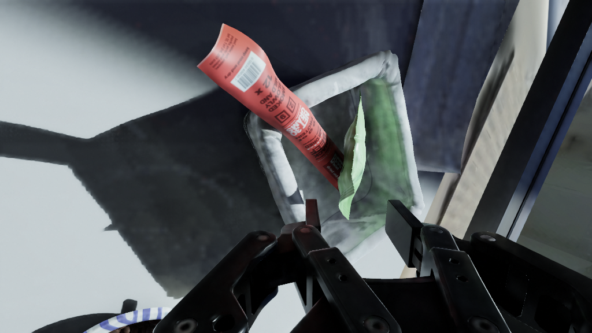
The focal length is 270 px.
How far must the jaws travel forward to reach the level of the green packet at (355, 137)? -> 7.9 centimeters.
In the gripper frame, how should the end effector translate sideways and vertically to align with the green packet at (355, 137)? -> Right: 1.7 centimeters; up: 3.6 centimeters.
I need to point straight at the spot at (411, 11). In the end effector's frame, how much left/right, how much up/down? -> Right: 11.1 centimeters; up: 17.3 centimeters.
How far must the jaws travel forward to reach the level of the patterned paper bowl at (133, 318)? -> 3.8 centimeters.
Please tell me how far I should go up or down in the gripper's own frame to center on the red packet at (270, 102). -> Up: 6.6 centimeters.
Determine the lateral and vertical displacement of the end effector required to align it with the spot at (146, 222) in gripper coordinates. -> Left: 17.5 centimeters; down: 4.6 centimeters.
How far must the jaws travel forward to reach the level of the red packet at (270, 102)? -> 2.2 centimeters.
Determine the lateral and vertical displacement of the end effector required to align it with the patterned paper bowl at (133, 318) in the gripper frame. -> Left: 17.5 centimeters; down: 11.7 centimeters.
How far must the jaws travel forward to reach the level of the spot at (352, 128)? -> 8.6 centimeters.
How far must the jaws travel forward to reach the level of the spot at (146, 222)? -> 7.8 centimeters.
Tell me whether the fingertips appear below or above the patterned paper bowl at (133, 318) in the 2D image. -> Above.
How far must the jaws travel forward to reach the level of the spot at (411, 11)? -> 22.9 centimeters.
